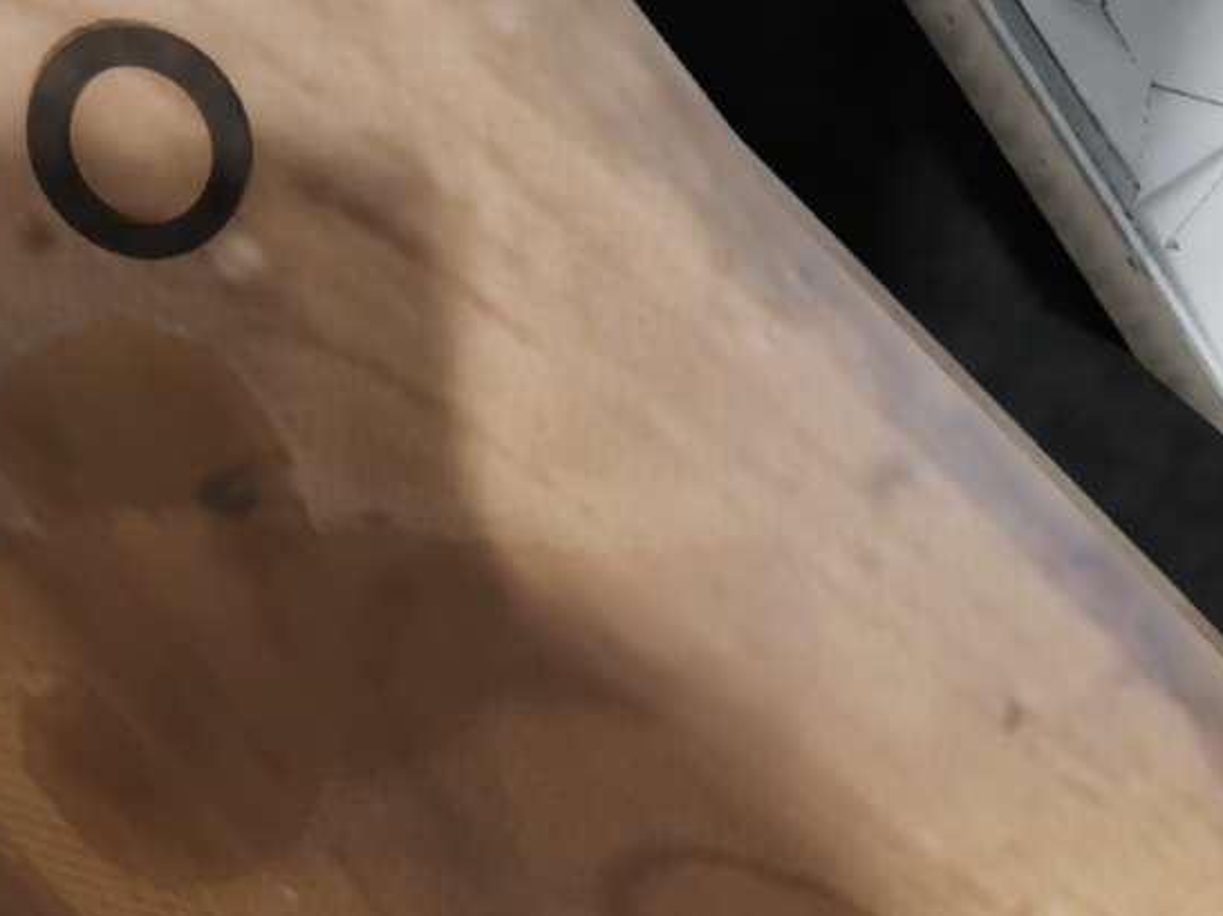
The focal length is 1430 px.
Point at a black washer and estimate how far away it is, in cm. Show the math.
Location: (122, 229)
Opposite edges: (43, 190), (237, 92)
Size in the image = √((237 - 43)² + (190 - 92)²) = 217 px
Physical size ≈ 2.0 cm
Distance from the camera = focal length × physical size / size in the image = 1430 × 2.0 / 217 = 13.2 cm
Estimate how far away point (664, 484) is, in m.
0.14
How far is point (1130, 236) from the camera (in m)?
0.62
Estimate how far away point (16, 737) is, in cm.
15.7
